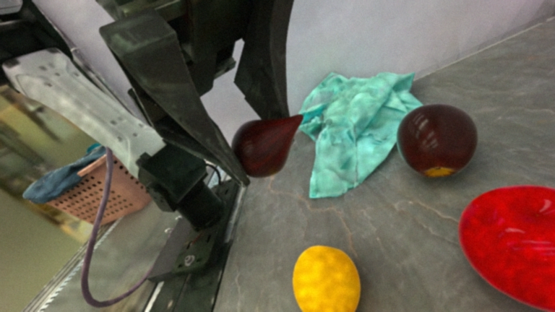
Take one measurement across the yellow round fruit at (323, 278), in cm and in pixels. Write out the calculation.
True size ≈ 5.6 cm
Opposite edges: (292, 278), (359, 278)
Size in pixels = 359 − 292 = 67 px
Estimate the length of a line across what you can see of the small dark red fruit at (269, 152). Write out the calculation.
True size ≈ 4.4 cm
Opposite edges: (265, 119), (273, 175)
Size in pixels = √((273 − 265)² + (175 − 119)²) = 57 px
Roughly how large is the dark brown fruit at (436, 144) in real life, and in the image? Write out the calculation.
True size ≈ 8.3 cm
Opposite edges: (434, 103), (439, 176)
Size in pixels = √((439 − 434)² + (176 − 103)²) = 73 px
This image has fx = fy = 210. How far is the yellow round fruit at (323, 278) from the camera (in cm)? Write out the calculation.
Depth = focal length × true size ÷ size in pixels = 210 × 5.6 ÷ 67 = 17.6 cm
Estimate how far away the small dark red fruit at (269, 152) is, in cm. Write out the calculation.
Depth = focal length × true size ÷ size in pixels = 210 × 4.4 ÷ 57 = 16.2 cm
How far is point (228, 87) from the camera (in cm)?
57.4
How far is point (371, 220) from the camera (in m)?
0.252
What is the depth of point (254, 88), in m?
0.175
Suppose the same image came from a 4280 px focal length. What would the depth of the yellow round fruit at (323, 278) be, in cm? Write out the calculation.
Depth = focal length × true size ÷ size in pixels = 4280 × 5.6 ÷ 67 = 357.7 cm
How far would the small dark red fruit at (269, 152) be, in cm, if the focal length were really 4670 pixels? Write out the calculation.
Depth = focal length × true size ÷ size in pixels = 4670 × 4.4 ÷ 57 = 360.5 cm
